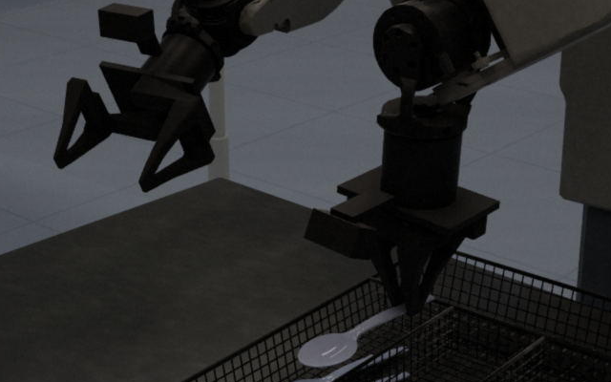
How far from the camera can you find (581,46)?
4.634 feet

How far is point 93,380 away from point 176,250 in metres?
0.26

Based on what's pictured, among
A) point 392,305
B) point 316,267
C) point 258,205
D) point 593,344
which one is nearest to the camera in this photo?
point 392,305

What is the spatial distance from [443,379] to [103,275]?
0.36 m

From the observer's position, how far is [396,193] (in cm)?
96.4

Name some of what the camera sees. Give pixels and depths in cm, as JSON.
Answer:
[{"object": "black wire cutlery basket", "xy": [476, 338], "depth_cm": 107.5}, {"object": "white plastic spoon", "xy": [332, 344], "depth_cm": 97.7}]

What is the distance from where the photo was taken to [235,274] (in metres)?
1.25

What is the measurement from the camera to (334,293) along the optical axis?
1.21 meters

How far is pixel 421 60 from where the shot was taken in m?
0.91

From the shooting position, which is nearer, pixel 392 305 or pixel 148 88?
pixel 392 305

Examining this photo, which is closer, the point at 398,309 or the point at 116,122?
the point at 398,309

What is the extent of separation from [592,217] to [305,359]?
2.054ft

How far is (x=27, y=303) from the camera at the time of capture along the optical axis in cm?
119.3

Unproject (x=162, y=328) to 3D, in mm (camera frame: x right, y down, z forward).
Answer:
(-122, 118, 1148)

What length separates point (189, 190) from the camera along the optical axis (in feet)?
4.75

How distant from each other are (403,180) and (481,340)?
0.726 feet

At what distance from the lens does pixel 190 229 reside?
1.35 metres

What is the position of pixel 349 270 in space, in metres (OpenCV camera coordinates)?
(0.042, 0.075, 1.256)
